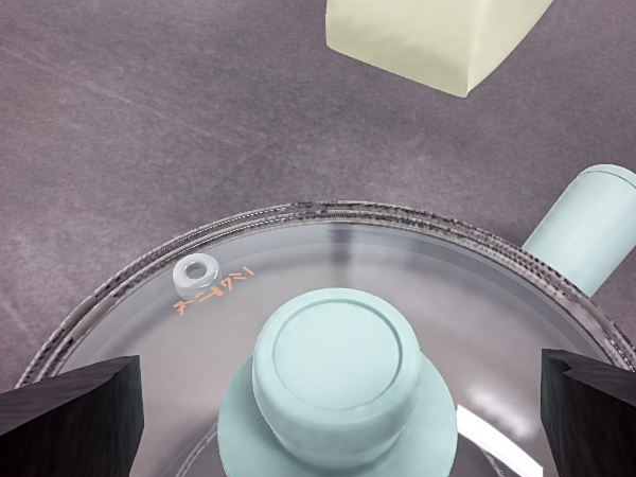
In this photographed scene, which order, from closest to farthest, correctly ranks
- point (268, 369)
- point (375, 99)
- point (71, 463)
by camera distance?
point (71, 463)
point (268, 369)
point (375, 99)

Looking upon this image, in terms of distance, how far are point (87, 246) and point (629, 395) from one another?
29.0 centimetres

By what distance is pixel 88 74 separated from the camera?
0.416 m

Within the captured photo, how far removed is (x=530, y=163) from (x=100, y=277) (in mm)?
209

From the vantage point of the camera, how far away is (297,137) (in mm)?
378

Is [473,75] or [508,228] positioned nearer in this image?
[473,75]

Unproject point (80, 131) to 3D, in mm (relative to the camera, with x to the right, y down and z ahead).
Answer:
(-122, -55, 383)

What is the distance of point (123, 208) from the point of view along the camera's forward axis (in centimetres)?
34.7

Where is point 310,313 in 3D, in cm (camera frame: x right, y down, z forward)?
(-0.1, 1.4, 14.1)

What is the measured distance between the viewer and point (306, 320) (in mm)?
140

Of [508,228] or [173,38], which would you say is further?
[173,38]

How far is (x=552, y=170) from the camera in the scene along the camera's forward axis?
359mm

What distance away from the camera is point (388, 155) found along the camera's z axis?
14.50 inches

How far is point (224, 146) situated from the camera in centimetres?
37.4

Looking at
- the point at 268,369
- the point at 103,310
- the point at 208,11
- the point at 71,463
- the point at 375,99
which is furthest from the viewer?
the point at 208,11

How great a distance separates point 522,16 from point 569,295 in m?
0.081

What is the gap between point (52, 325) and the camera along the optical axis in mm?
304

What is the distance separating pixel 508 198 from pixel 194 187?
14.9 cm

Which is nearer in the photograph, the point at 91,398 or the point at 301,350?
the point at 91,398

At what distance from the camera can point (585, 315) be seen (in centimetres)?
18.9

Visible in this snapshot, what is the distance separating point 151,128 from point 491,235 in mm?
230

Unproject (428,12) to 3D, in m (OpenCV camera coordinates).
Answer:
(0.021, -0.042, 0.138)

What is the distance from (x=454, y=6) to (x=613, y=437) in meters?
0.086
